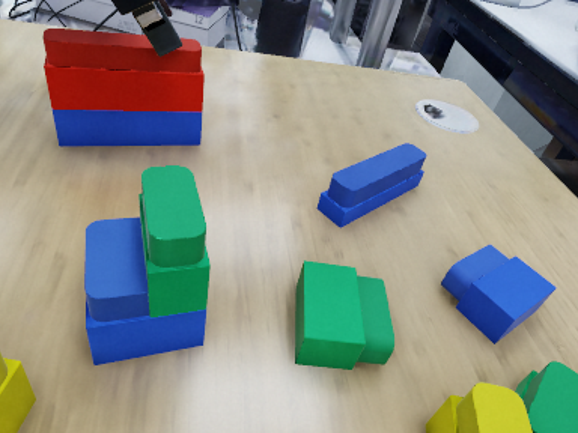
Question: Let me know the depth of the green block at 345,313. Use centimeters. Number only.
Answer: 27.6

Question: Checking: how far is the red block at 97,63 from my camera right now? Use centimeters. Number only.
Answer: 36.6

Question: Which is further off, the large blue block at 127,134 or the spot at 256,357?
Answer: large blue block at 127,134

Question: Distance between the spot at 23,139 and the spot at 256,357 please
Use centimeters. Number only.
Answer: 29.9

Question: Give me the range from the camera to the spot at 413,304. Use centimeters. Number only.
Answer: 33.4

Question: depth from camera for the spot at 444,414
Use centimeters. Number only.
Answer: 24.0

Question: What's the z-distance of the spot at 331,68 from the camera? Use centimeters. Number only.
Answer: 66.9

